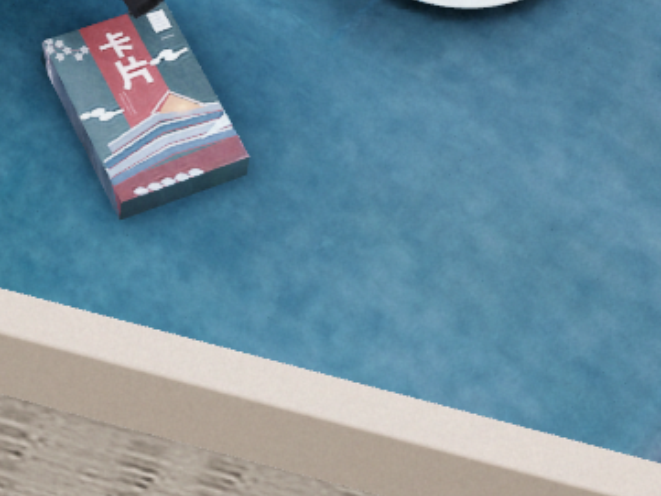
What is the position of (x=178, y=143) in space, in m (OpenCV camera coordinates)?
(-0.104, -0.072, 2.022)

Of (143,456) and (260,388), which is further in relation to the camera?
(143,456)

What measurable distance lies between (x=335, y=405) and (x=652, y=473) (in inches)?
3.62

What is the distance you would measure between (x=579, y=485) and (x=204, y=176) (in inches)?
47.01

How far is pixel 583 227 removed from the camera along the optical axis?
2.044 meters

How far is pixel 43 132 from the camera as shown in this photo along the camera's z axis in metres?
2.040

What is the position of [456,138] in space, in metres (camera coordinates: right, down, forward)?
(0.089, -0.077, 2.074)

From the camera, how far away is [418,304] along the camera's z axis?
1.997 metres

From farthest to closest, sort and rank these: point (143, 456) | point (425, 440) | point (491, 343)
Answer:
point (491, 343)
point (143, 456)
point (425, 440)

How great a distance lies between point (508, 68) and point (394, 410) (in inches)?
50.55

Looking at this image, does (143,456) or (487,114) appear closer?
(143,456)

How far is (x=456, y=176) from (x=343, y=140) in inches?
3.28

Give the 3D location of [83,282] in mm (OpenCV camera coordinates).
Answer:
(-166, 23, 1979)

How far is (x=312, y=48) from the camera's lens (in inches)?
82.78

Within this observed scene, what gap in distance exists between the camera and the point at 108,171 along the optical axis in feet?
6.576

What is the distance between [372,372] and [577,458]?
112.4cm

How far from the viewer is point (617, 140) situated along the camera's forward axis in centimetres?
208.7

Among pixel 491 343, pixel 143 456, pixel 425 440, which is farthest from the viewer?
pixel 491 343

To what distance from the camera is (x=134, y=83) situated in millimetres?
2045

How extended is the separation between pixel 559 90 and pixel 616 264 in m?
0.148

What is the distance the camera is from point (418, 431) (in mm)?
841

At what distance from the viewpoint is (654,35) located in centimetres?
214.0

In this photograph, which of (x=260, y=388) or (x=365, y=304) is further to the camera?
(x=365, y=304)
